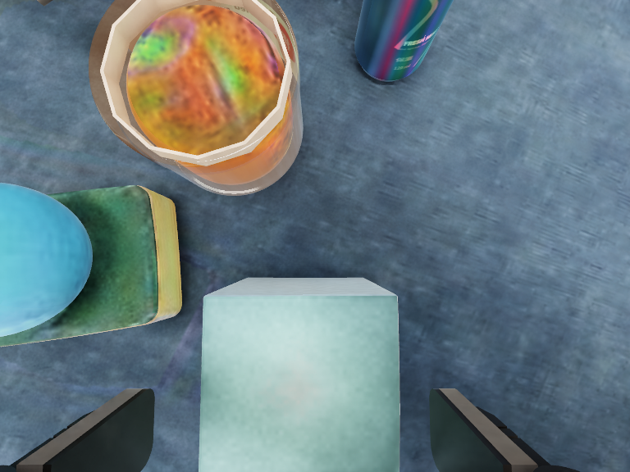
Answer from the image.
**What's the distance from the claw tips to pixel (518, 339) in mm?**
~148 mm.

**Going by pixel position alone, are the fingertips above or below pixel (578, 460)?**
Above.

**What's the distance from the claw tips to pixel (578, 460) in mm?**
~188 mm.

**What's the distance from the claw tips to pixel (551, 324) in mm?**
~166 mm.

